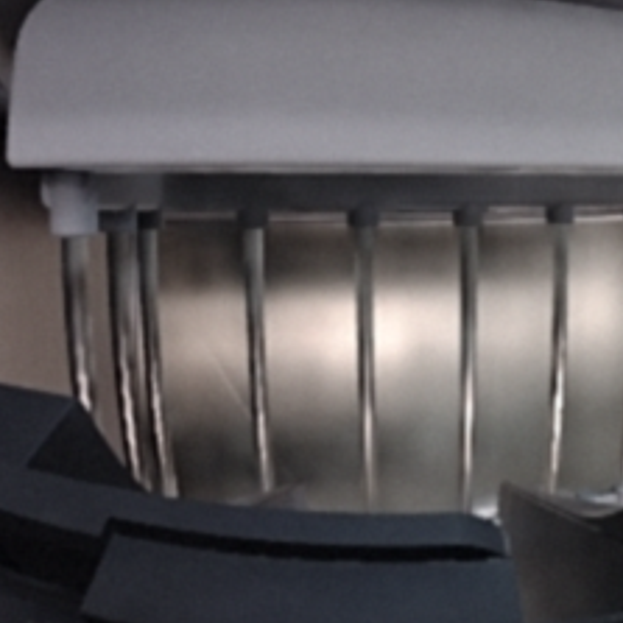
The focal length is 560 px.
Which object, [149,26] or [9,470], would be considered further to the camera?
[149,26]

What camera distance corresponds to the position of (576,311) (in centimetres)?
25.5

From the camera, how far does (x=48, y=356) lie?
161 mm

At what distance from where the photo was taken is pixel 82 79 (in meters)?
0.089

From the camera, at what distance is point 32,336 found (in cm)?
14.9

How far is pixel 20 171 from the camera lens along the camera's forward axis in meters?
0.137

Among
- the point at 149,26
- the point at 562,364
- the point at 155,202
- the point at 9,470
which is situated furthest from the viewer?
the point at 562,364

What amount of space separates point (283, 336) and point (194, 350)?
1.57 inches

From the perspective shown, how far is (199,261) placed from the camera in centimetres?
24.7

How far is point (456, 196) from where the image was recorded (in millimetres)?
166

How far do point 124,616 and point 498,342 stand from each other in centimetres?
24.0

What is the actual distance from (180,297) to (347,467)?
105 millimetres

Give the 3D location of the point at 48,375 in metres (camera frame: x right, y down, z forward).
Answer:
(-0.080, 0.023, 0.160)

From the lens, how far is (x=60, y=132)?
9.1cm

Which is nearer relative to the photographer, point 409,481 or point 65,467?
point 65,467

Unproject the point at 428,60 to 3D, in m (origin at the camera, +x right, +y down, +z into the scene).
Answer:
(0.021, -0.045, 0.092)

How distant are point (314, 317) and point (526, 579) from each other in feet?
0.504

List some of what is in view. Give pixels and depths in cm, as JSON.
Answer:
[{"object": "grey dish rack", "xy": [252, 104], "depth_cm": 9.2}]
